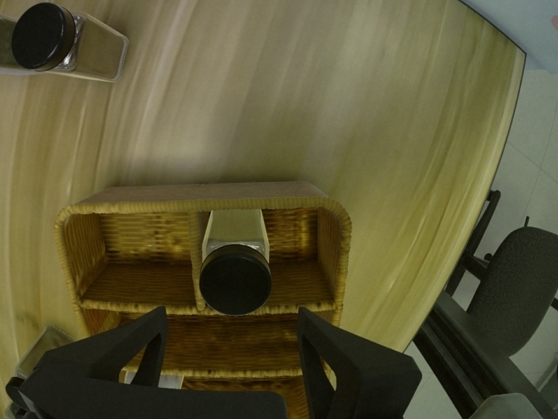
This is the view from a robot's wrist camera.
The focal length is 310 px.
The distance between the lens and the spot at pixel (97, 88) is 24.6 cm.
Relative to where the gripper currently aims, the spot at pixel (58, 154) lies 17.1 cm to the left and 6.7 cm up.
Measured at the fingertips, my distance to the spot at pixel (339, 271) is 9.7 cm.
From the hand's current position, the spot at pixel (97, 88) is to the left.
Relative to where the jaws point in the wrist view, the spot at pixel (97, 88) is 12.3 cm up.
